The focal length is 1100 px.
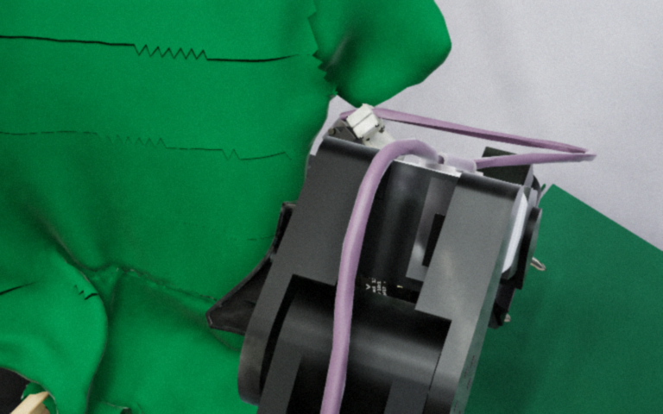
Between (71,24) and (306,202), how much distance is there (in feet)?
0.986

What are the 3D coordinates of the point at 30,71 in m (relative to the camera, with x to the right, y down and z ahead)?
(-0.197, -0.089, 0.722)

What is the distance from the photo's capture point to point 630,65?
1023mm

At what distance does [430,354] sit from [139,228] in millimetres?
424

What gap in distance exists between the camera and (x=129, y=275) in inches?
34.26

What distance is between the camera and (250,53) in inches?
28.59

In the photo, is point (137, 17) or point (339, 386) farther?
point (137, 17)

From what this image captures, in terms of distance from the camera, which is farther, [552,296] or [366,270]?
[552,296]

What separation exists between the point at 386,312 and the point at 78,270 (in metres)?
0.444

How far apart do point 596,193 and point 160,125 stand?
1.717 feet

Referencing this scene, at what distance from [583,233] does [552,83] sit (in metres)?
0.153

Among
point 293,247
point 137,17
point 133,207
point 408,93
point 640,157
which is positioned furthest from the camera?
point 408,93

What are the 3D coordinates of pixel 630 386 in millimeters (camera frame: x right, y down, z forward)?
(244, 147, 899)

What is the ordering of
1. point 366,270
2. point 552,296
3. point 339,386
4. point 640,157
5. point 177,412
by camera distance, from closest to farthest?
point 339,386 → point 366,270 → point 177,412 → point 552,296 → point 640,157

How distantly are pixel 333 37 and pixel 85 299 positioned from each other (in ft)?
0.930

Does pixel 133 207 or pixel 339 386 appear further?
pixel 133 207

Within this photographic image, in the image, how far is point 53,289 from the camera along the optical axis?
85.0 centimetres

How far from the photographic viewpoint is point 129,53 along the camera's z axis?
72.1 centimetres

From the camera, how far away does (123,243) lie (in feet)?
2.783

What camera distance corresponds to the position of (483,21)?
1065mm

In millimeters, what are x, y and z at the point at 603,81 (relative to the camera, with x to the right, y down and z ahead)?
(258, -119, 1042)

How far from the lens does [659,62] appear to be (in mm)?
1008

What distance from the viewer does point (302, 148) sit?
788mm
